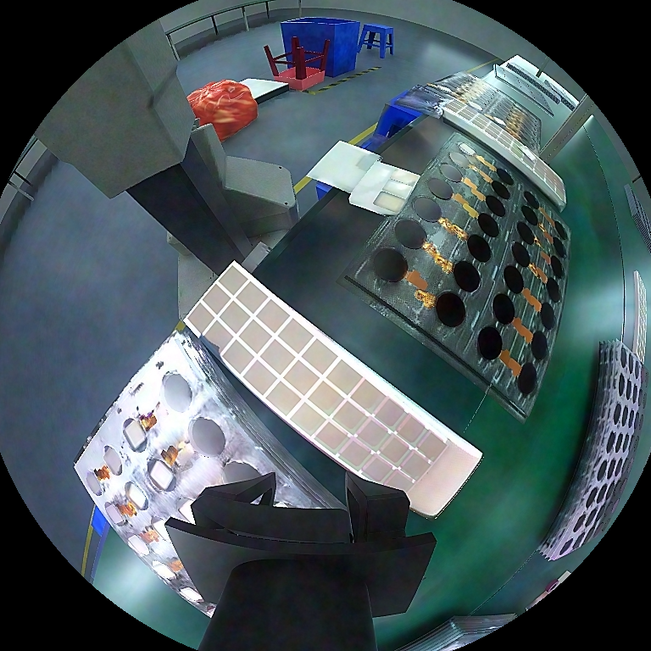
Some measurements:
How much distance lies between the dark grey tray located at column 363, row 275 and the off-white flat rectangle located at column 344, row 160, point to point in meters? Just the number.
0.168

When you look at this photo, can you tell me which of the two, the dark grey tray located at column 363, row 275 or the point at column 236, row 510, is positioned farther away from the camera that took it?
dark grey tray located at column 363, row 275

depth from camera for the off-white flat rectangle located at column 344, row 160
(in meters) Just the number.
0.273

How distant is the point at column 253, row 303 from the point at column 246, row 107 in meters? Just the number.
1.705

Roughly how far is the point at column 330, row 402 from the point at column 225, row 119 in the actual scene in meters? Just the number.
1.726

